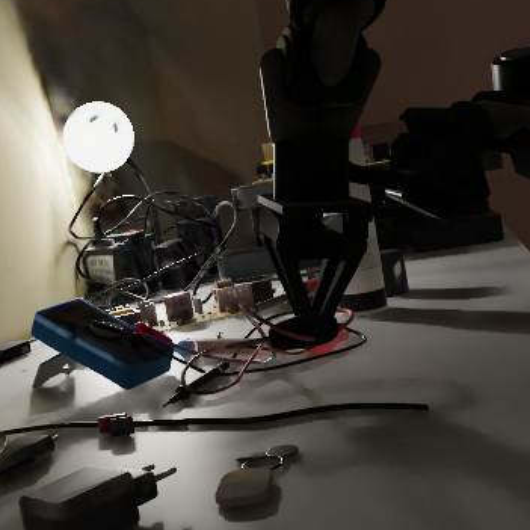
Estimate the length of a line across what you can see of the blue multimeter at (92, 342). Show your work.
Actual size: about 11.9 cm
Edges: (40, 342), (168, 344)
Apparent size = sqrt((168 - 40)^2 + (344 - 342)^2) = 128 px
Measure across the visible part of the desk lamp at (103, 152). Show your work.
Actual size: about 10.4 cm
Edges: (72, 162), (134, 144)
Apparent size = sqrt((134 - 72)^2 + (162 - 144)^2) = 65 px
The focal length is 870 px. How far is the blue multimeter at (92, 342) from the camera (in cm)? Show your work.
Distance from the camera = focal length * actual size / apparent size = 870 * 11.9 / 128 = 80.9 cm
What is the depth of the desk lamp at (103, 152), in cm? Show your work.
Distance from the camera = focal length * actual size / apparent size = 870 * 10.4 / 65 = 139.2 cm
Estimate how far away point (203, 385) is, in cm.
73.5
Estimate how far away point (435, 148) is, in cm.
79.2
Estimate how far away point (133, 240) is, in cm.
137.9
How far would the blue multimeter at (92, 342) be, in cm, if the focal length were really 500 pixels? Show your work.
Distance from the camera = focal length * actual size / apparent size = 500 * 11.9 / 128 = 46.5 cm
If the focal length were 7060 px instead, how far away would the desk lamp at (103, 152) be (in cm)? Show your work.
Distance from the camera = focal length * actual size / apparent size = 7060 * 10.4 / 65 = 1129.6 cm
